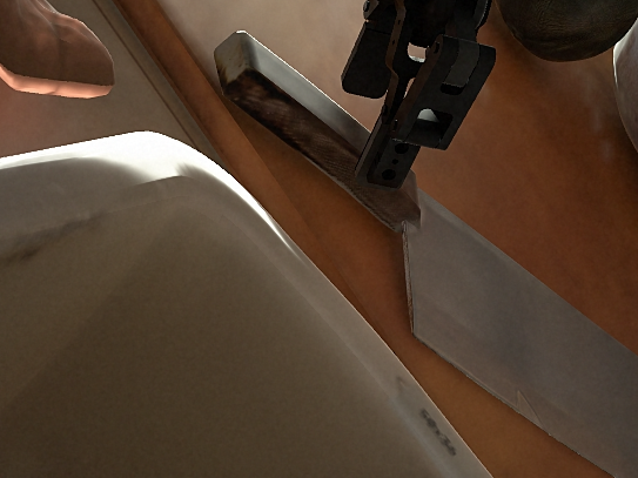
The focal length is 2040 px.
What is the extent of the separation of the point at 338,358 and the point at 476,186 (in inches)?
12.20

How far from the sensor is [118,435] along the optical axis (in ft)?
2.736

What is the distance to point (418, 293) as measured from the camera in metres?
0.942

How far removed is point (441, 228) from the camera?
99.2 cm

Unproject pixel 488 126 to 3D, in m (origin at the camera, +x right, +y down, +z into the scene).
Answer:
(0.097, -0.065, 1.170)

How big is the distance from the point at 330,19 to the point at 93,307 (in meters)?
0.331

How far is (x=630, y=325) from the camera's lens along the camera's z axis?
1.154m

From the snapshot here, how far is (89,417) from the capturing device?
836 millimetres

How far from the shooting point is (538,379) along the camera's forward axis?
99.0cm

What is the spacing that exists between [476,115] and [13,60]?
1.521ft

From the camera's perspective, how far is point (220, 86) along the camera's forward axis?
3.038 feet

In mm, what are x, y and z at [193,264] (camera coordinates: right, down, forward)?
(-50, 10, 815)

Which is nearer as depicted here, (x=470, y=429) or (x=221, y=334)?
(x=221, y=334)

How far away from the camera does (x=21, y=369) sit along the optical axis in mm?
788

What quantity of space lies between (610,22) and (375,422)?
0.532m

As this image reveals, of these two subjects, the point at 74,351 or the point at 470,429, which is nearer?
the point at 74,351

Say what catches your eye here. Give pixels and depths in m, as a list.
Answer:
- steel cleaver (628,396): 1.057 m

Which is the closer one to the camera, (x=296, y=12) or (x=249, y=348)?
(x=249, y=348)
